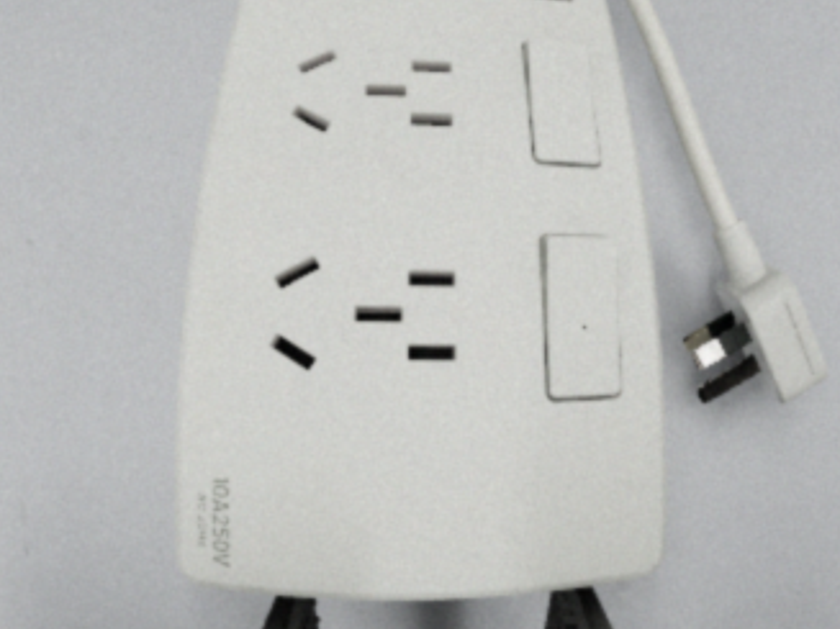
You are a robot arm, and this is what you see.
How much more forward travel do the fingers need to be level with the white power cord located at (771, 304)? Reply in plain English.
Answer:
Estimated 4.3 cm.
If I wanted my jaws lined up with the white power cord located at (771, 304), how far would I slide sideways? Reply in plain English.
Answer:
Roughly 8.9 cm to the right.
